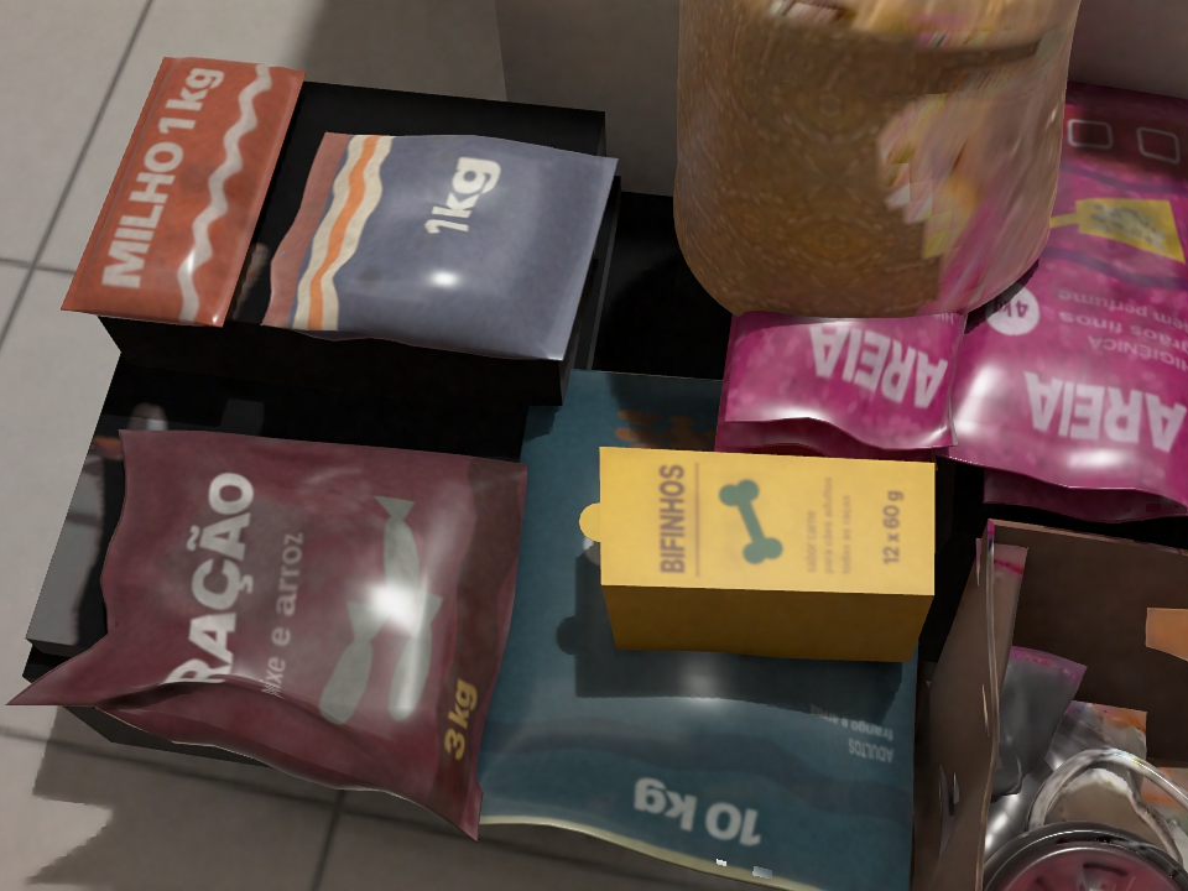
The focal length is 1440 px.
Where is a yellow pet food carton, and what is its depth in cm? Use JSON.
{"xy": [689, 585], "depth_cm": 85.7}
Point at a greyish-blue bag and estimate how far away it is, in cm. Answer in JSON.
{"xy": [368, 214], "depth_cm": 98.7}
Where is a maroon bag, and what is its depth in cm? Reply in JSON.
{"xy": [291, 594], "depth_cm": 97.2}
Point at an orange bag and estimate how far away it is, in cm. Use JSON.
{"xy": [155, 235], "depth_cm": 101.6}
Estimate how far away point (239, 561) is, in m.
0.992
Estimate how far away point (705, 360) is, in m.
1.154
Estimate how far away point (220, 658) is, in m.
0.955
